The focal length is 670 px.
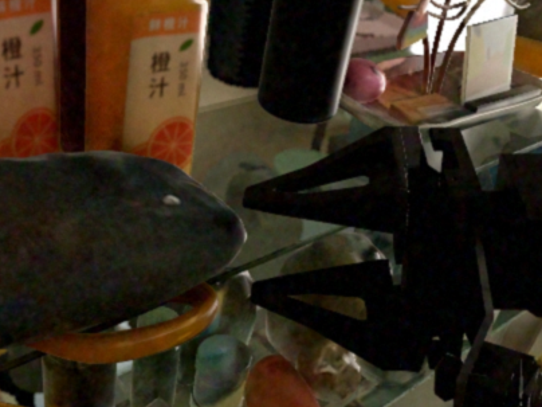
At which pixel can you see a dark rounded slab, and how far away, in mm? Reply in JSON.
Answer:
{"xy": [31, 266], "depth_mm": 282}

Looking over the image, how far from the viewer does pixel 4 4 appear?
33.2 cm

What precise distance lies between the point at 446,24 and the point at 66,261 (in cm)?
53.9

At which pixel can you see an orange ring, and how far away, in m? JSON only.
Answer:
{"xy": [83, 343], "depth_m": 0.289}

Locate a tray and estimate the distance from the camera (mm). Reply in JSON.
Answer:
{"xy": [428, 65], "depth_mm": 573}

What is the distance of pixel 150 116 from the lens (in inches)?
14.63

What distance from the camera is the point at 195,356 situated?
1.989 feet

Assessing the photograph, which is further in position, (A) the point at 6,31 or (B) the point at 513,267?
(A) the point at 6,31

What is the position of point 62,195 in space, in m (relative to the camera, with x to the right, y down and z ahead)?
(-0.101, -0.004, 0.318)

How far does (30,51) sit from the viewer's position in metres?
0.355

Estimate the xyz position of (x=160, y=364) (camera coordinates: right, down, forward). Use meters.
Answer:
(-0.092, 0.134, 0.552)

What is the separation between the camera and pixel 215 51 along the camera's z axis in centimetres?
50.8

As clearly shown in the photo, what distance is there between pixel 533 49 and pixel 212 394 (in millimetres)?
464

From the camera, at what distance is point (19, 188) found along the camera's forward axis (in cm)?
31.1

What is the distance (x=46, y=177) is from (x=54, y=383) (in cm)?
24.7

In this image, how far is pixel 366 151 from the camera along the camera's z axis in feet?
1.052

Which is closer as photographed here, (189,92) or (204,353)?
(189,92)

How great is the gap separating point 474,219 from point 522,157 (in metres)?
0.062

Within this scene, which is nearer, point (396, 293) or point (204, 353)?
point (396, 293)

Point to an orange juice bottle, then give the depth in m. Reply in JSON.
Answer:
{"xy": [133, 71], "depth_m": 0.349}

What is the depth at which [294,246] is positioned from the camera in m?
0.397
